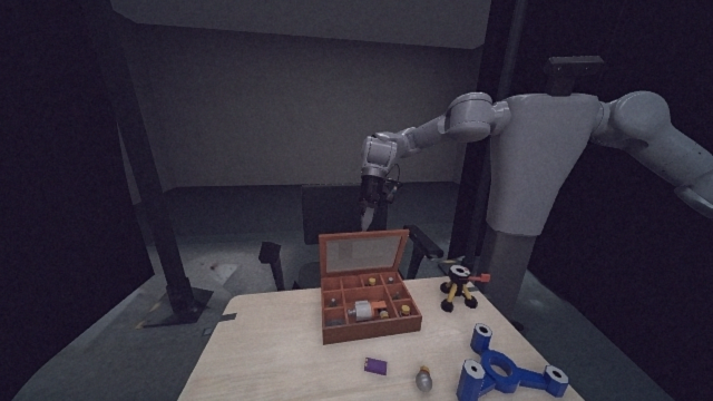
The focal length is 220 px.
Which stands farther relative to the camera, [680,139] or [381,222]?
[381,222]

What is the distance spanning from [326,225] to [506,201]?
2.496 feet

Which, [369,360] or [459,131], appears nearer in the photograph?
[369,360]

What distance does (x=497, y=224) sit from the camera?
0.728 m

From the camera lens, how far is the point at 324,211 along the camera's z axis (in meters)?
1.084

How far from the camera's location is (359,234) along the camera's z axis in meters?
0.607

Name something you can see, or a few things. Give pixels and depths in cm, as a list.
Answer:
- stand [457, 272]: 64.7 cm
- brown wooden compartment box [389, 252]: 68.4 cm
- forked cylinder [359, 309]: 59.8 cm

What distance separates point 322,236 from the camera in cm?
59.0

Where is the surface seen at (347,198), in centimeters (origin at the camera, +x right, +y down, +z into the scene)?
(-4.7, -0.8, 108.4)

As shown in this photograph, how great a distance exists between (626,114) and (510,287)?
596 millimetres

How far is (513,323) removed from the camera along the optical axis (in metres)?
1.264

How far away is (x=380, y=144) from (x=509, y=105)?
0.379m

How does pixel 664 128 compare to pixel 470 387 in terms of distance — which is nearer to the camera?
pixel 470 387

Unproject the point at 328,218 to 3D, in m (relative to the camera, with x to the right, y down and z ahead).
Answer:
(-0.143, 0.092, 1.100)

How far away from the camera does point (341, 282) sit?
689 mm

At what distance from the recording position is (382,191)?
64.7cm

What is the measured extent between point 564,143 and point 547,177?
3.91 inches

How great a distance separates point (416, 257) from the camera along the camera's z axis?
92.8cm
